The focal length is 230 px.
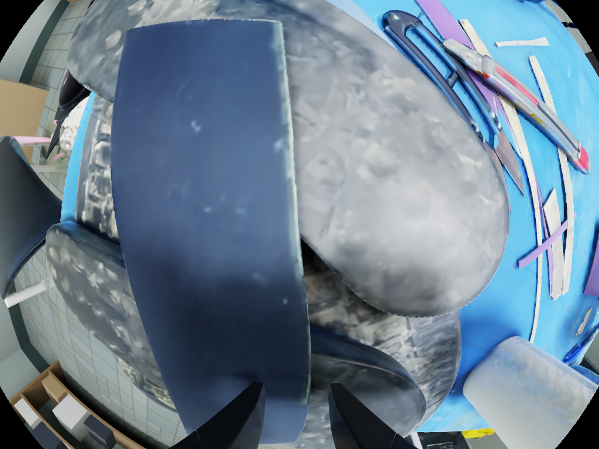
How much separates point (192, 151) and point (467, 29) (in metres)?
0.149

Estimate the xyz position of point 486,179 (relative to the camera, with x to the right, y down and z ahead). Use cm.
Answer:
(6.9, -1.7, 6.6)

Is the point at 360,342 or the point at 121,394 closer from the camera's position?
the point at 360,342

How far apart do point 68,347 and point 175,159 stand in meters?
1.804

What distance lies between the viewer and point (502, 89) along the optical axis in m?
0.070

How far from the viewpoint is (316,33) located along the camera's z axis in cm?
6.0

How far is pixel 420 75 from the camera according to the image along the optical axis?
0.061 m

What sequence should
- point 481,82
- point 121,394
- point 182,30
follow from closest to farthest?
point 182,30 < point 481,82 < point 121,394

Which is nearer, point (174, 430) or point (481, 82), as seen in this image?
point (481, 82)

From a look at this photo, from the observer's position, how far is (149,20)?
2.33 inches

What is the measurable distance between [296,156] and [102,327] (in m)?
0.135

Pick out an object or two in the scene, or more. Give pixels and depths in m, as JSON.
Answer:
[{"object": "black thread snips", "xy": [402, 23], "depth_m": 0.073}, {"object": "dark rectangular sheet", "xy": [222, 225], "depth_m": 0.071}, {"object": "narrow beige strip", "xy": [517, 130], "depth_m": 0.080}, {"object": "wide beige strip", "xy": [556, 245], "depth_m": 0.090}]

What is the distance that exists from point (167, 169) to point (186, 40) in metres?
0.049

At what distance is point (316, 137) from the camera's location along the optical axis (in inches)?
2.65

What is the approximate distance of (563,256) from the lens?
0.296ft

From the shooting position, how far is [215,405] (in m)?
0.088

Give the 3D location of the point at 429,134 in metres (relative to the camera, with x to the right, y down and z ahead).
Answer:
(0.043, -0.029, 0.065)

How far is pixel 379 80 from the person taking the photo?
6.3cm
